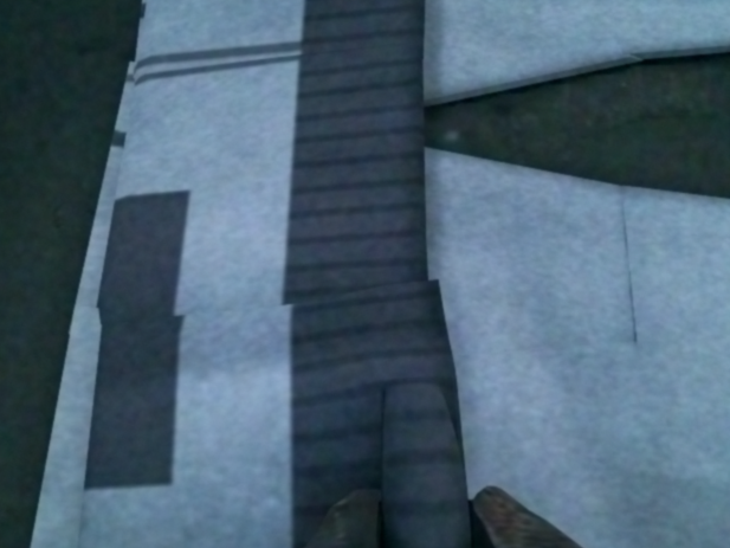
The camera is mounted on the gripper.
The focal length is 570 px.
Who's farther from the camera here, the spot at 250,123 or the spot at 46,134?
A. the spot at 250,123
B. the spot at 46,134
B. the spot at 46,134
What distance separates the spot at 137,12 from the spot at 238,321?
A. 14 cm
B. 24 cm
A. 14 cm
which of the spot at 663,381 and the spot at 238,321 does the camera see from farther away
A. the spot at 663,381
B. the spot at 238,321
A. the spot at 663,381
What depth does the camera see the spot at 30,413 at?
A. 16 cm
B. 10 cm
A. 16 cm
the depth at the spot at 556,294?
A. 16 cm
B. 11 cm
A. 16 cm
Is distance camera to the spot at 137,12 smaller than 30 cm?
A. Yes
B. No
A. Yes
